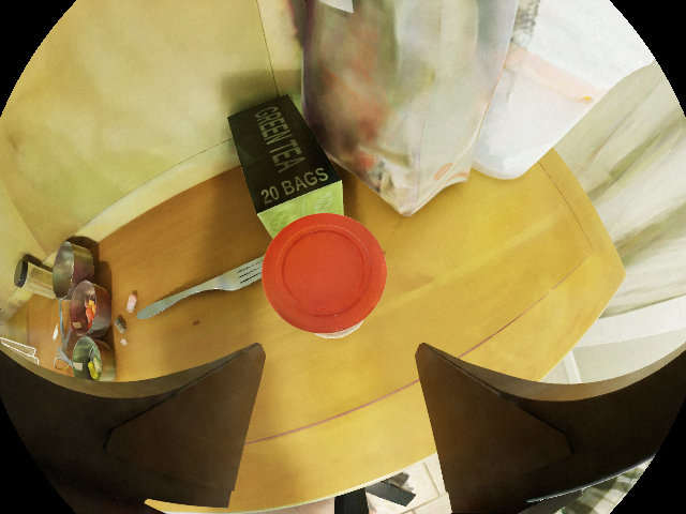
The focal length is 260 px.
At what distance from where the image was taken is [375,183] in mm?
225

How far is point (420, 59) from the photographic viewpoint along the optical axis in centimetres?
10.9

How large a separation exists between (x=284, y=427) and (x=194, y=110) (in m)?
0.321

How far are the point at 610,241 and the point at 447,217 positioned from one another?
1.087ft

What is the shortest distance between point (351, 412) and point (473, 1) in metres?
0.329

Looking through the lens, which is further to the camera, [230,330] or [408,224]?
[408,224]

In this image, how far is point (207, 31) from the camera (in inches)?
5.32

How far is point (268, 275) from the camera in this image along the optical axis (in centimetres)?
10.2

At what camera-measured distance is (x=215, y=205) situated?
0.271 meters

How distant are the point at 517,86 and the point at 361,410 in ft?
1.069

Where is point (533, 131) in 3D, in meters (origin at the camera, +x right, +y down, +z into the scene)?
(0.195, -0.129, 0.188)

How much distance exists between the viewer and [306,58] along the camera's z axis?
18.9 cm

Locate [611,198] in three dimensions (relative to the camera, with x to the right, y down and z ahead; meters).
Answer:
(0.813, -0.177, 0.448)

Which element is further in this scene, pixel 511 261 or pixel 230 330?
pixel 511 261

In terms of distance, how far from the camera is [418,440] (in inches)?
7.39

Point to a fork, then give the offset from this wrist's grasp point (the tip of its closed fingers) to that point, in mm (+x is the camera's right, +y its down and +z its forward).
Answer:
(233, 275), offset (-109, -26, 125)

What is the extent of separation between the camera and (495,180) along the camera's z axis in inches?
11.19

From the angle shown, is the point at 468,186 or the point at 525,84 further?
the point at 468,186
